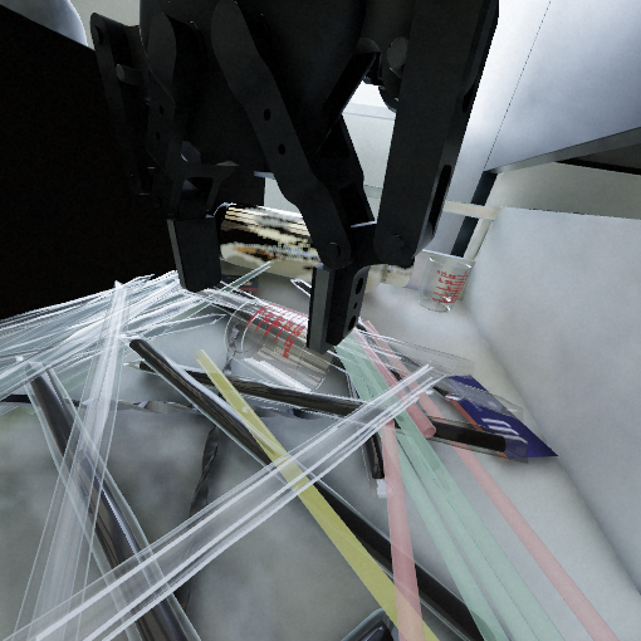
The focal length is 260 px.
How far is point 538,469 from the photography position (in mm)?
130

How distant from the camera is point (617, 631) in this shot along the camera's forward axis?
0.269 ft

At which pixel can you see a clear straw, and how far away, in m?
(164, 331), 0.151 m

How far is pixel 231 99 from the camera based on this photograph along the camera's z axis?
3.13 inches

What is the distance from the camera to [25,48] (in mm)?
129

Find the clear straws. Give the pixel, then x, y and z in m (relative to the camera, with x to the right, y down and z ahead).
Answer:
[137,575], at (-0.039, 0.054, 0.056)

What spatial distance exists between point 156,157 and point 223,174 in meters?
0.029

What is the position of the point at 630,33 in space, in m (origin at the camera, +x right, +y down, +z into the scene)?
(0.165, -0.153, 0.139)

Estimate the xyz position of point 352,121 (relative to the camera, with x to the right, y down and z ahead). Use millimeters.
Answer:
(213, -1312, 1716)

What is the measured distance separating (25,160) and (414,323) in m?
0.289

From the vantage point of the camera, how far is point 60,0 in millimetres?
280

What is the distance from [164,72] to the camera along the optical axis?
7.8cm

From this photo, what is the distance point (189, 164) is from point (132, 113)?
0.034m

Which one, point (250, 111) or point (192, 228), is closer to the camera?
point (250, 111)

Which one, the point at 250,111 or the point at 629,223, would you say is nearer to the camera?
the point at 250,111

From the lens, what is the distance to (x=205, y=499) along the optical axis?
0.093m

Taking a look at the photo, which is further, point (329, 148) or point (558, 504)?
point (558, 504)

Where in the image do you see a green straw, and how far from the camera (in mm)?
(469,520), 83 mm

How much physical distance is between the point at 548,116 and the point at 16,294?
0.382 metres

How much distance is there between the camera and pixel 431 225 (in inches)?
3.18

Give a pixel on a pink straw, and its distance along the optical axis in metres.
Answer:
(470,460), 0.110 metres
